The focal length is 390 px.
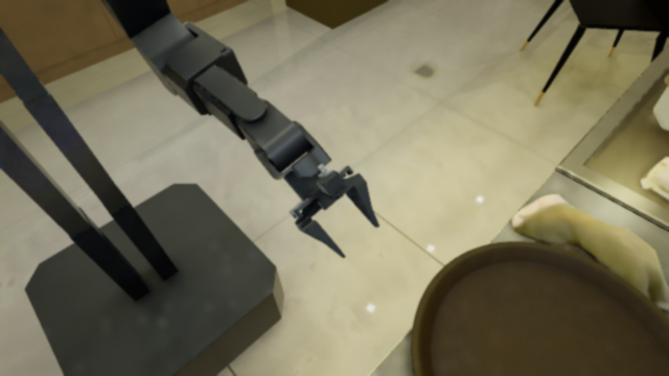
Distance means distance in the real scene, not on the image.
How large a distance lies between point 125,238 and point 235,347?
1.706 ft

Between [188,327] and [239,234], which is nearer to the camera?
[188,327]

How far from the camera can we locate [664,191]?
65.0 centimetres

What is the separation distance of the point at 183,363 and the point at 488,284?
856 mm

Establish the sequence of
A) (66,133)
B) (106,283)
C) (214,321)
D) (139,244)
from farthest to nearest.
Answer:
(106,283) → (214,321) → (139,244) → (66,133)

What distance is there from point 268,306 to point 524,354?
84.2 cm

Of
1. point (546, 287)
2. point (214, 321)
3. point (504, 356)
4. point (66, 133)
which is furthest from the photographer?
point (214, 321)

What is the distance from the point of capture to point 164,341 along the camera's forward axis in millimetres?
1074

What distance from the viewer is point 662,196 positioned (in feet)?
2.154

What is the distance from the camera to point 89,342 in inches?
42.40

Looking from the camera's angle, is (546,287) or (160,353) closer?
(546,287)

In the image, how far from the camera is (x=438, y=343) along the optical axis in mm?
507

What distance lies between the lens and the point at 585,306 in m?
0.534

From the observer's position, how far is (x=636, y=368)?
1.582 feet

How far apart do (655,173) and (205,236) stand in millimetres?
1185

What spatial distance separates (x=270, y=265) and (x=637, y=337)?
93.1 cm

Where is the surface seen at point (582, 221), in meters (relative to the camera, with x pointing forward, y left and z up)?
(0.585, -0.377, -0.052)

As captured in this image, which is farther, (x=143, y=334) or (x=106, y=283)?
(x=106, y=283)

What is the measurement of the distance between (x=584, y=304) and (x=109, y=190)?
0.944 metres

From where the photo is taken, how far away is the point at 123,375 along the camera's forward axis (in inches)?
40.12

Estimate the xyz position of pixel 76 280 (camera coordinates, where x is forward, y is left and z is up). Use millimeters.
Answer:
(1199, 802, -288)

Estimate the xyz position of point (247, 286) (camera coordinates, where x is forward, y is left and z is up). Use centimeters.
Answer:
(117.2, 26.6, -30.1)

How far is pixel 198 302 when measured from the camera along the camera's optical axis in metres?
1.144
